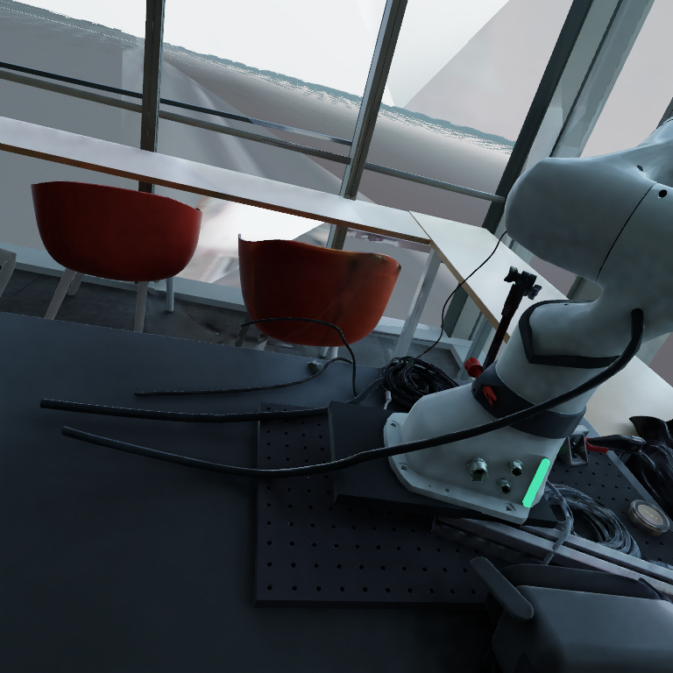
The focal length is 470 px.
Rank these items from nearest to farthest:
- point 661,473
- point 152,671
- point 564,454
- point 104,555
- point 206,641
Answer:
1. point 152,671
2. point 206,641
3. point 104,555
4. point 564,454
5. point 661,473

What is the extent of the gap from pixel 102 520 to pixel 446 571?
1.268 feet

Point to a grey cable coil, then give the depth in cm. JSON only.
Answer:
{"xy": [562, 498], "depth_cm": 64.6}

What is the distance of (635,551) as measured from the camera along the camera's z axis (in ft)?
1.98

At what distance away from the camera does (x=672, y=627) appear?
44.1 cm

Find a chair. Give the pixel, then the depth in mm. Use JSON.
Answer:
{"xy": [113, 239], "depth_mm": 1620}

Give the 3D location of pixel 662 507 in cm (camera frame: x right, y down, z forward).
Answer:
(57.2, 30.0, 81.8)

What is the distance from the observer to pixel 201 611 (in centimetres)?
44.8

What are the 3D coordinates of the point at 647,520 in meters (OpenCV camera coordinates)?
(0.448, 0.266, 0.672)

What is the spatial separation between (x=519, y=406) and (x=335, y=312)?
1135 millimetres

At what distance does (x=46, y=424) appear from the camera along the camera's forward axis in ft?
1.95

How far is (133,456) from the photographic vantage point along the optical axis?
0.59 metres

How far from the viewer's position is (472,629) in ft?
1.64

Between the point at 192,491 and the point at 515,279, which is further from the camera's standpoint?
the point at 515,279

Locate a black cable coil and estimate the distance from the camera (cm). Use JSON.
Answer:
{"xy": [392, 376], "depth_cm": 86.6}

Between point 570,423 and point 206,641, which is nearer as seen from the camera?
point 206,641

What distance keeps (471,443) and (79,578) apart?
1.410 feet

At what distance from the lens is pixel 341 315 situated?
165.0 centimetres

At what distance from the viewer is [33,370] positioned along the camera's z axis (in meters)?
0.67

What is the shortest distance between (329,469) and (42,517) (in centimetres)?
30.9
